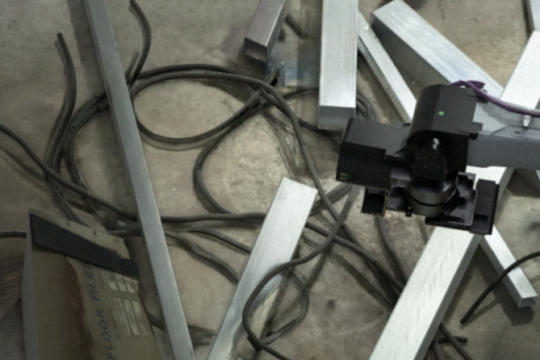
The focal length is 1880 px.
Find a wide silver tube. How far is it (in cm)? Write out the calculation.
Pixel: (341, 90)
Edges: (320, 64), (356, 65)
Size in pixels = √((356 − 320)² + (65 − 64)²) = 36 px
True size ≈ 4.8 cm
Depth = focal length × true size / size in pixels = 1880 × 4.8 / 36 = 250.7 cm
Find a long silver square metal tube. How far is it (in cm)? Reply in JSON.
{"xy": [443, 276], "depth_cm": 226.3}
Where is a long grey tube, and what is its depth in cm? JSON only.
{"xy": [170, 324], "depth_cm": 227.3}
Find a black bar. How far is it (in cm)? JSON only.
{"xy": [56, 242], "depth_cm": 220.9}
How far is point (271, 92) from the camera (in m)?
2.521
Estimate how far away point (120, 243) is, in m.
2.339
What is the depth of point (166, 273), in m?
2.322
